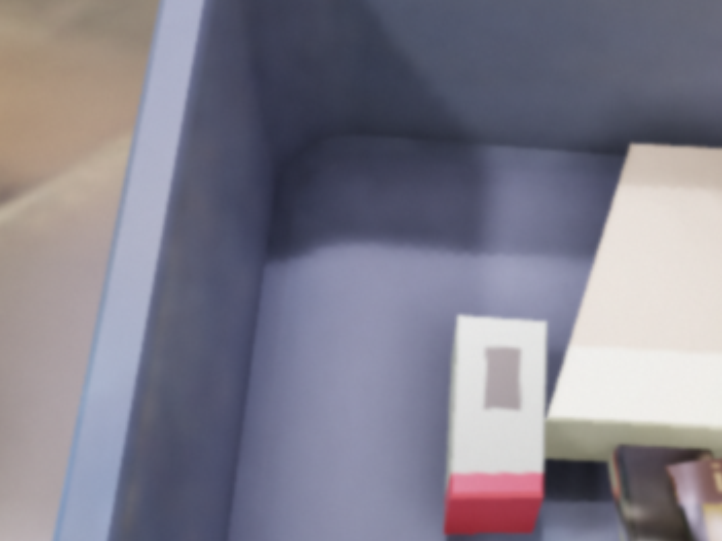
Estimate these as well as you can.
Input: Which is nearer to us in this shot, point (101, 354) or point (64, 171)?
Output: point (101, 354)
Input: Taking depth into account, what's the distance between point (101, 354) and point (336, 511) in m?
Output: 0.068 metres
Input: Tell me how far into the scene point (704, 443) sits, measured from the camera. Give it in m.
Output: 0.235 metres
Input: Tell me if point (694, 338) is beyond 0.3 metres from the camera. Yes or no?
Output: no
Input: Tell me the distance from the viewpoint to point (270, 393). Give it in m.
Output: 0.247 metres
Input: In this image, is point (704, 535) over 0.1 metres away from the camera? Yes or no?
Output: yes
